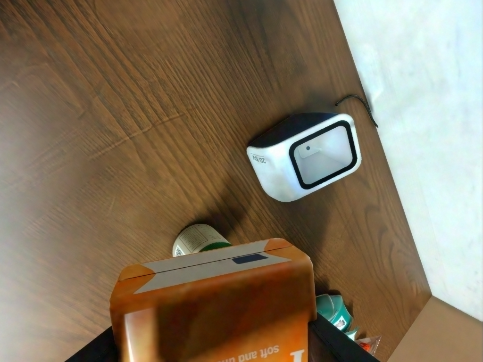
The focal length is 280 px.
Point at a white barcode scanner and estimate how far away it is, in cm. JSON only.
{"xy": [318, 160], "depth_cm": 38.9}
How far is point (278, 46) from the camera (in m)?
0.37
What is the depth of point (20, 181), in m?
0.26
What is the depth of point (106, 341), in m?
0.07
